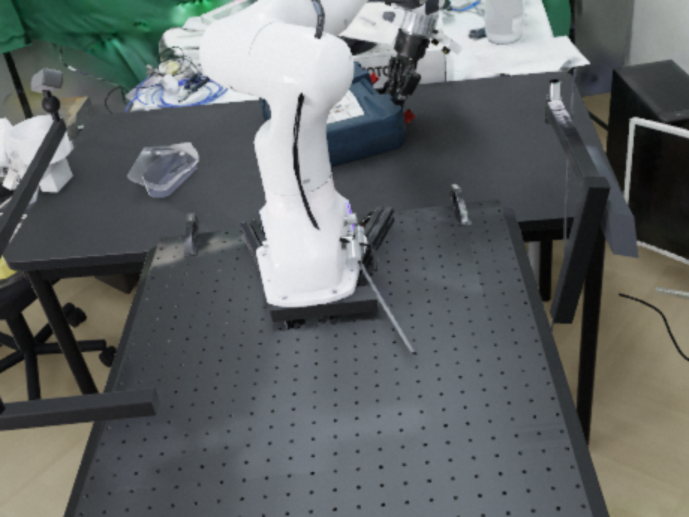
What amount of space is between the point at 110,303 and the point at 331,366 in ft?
5.88

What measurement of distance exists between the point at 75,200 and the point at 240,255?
2.030ft

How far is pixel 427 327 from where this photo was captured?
126.7 cm

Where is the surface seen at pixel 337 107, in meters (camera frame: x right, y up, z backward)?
(-0.015, 0.352, -1.942)

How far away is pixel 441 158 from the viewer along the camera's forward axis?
6.131 ft

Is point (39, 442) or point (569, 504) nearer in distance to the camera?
point (569, 504)

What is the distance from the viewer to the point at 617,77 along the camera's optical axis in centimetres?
272.1

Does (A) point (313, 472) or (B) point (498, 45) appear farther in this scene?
(B) point (498, 45)

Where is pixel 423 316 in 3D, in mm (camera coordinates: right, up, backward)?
(124, -92, -1289)

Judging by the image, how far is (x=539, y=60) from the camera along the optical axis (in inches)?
90.29

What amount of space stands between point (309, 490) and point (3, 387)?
181.5 centimetres

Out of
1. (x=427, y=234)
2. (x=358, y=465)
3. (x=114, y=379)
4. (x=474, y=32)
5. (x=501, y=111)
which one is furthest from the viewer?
(x=474, y=32)

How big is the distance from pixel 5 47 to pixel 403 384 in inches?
101.73

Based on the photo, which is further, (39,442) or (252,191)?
(39,442)

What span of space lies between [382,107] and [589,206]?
872 mm

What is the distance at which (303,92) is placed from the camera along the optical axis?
3.724 ft

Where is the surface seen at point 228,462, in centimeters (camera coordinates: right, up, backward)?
(-15.5, -27.3, -109.8)

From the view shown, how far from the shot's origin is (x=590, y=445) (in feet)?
6.78

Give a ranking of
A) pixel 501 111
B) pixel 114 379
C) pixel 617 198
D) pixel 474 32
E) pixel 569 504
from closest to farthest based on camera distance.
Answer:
pixel 569 504, pixel 617 198, pixel 114 379, pixel 501 111, pixel 474 32

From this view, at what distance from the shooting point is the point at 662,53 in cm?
319.3

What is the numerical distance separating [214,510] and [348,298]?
0.39 m

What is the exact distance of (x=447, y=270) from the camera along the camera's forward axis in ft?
4.52

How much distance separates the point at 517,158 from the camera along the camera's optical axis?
1826 millimetres
